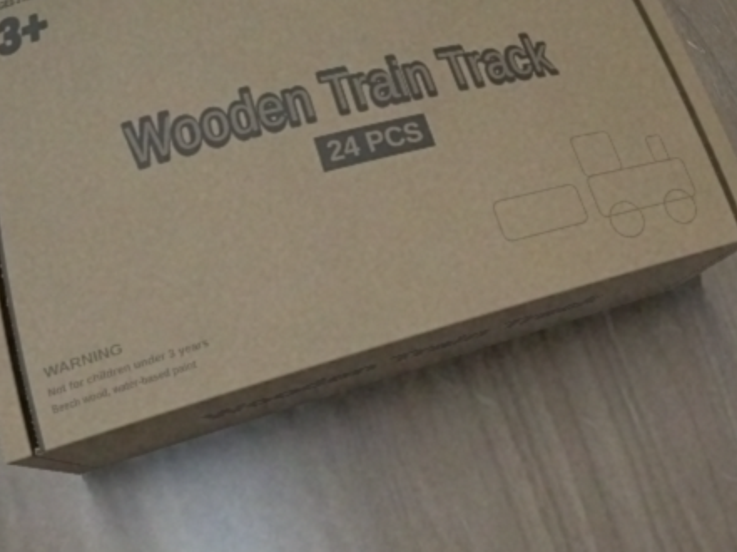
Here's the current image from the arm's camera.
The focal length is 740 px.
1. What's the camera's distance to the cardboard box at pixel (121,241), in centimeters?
about 17.2cm
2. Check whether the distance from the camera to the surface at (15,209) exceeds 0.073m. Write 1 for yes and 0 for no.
1
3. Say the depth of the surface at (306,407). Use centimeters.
about 22.7cm
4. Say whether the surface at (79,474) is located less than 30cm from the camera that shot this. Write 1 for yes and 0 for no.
1
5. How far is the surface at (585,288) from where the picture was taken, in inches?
about 7.3in
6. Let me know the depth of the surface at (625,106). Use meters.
about 0.198m
